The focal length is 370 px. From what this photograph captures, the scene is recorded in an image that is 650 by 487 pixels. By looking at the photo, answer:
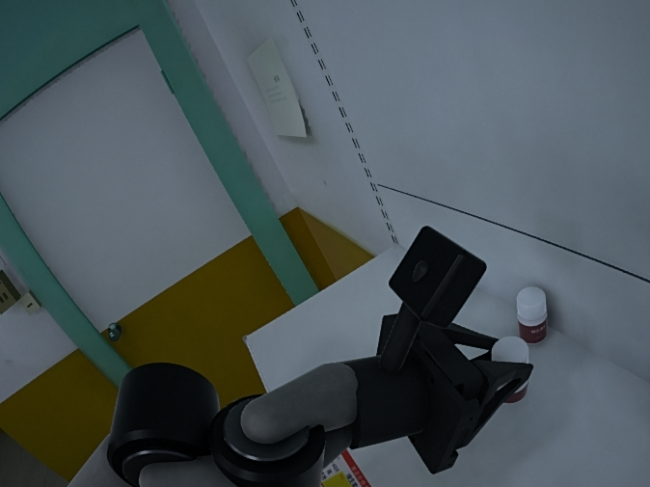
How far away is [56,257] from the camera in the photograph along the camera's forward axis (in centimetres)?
120.9

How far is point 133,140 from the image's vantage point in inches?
47.90

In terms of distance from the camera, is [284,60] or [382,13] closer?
[382,13]

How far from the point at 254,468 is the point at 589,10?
0.945ft

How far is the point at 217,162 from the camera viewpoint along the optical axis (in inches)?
53.56

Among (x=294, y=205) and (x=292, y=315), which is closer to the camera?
(x=292, y=315)

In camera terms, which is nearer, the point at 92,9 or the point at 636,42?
the point at 636,42

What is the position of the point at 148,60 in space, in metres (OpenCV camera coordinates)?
(-0.657, -0.669, 1.145)

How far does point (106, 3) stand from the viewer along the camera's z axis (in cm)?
99.3

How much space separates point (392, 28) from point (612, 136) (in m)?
0.219

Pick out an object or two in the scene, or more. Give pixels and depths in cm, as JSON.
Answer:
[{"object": "maroon label bottle", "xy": [533, 334], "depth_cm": 31.8}]

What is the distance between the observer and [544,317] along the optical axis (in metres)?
0.310

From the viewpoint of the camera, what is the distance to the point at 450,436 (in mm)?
179

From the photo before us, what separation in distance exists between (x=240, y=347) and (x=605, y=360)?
5.157 feet

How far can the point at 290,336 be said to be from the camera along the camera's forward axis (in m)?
0.507

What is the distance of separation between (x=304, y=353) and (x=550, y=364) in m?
0.296

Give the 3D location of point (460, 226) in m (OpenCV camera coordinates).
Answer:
(0.153, -0.019, 0.400)

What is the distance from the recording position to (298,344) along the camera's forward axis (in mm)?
485
